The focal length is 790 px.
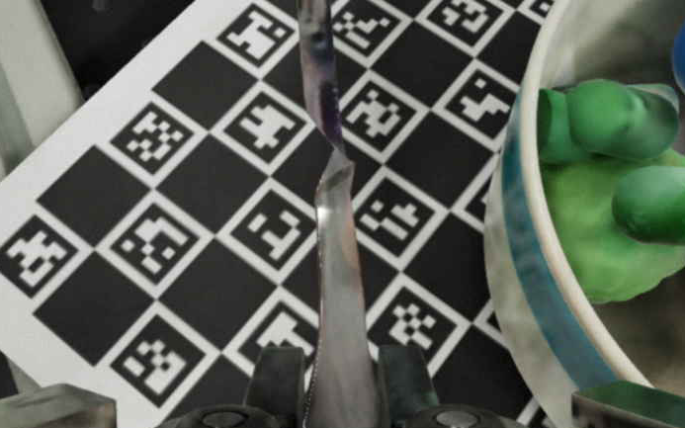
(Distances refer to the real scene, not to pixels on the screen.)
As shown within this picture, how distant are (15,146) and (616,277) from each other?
162mm

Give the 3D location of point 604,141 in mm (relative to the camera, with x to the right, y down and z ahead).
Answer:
(46, -13, 138)

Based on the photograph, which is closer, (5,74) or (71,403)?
(71,403)

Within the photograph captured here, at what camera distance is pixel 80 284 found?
0.603ft

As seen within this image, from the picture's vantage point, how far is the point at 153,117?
20.2 centimetres

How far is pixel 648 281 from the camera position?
0.153m

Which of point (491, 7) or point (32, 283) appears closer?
point (32, 283)

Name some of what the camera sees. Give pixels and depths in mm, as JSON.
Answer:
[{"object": "metal utensil", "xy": [346, 411], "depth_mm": 125}]

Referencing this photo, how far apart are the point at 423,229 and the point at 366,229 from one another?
14 mm

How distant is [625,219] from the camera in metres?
0.133

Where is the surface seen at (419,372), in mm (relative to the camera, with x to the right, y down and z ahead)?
(11, 23, 117)

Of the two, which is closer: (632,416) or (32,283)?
(632,416)

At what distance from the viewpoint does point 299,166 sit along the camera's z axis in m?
0.196

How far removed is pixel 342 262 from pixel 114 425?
59 millimetres

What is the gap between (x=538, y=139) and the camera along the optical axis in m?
0.144

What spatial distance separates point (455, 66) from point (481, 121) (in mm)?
17

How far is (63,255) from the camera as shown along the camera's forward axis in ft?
0.612

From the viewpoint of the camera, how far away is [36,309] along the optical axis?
0.594 feet
